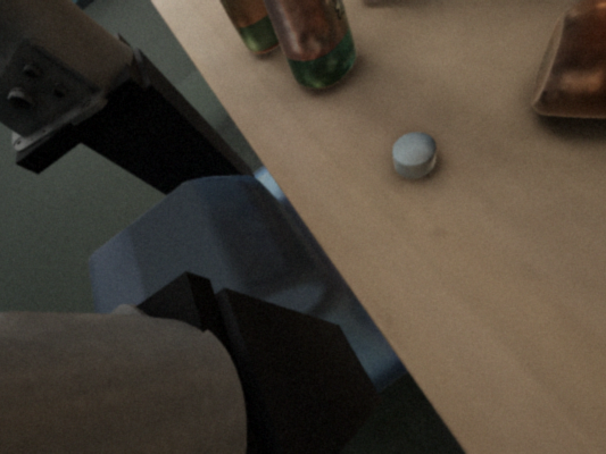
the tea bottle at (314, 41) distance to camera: 22.8 centimeters
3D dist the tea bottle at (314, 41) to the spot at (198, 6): 36.8 centimeters
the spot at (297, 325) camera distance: 32.0 centimeters
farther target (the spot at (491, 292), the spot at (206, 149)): The spot at (206, 149)
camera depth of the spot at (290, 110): 28.0 centimeters
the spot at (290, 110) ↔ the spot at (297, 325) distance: 23.6 centimeters
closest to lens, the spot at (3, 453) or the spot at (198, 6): The spot at (3, 453)
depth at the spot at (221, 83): 34.8 centimeters
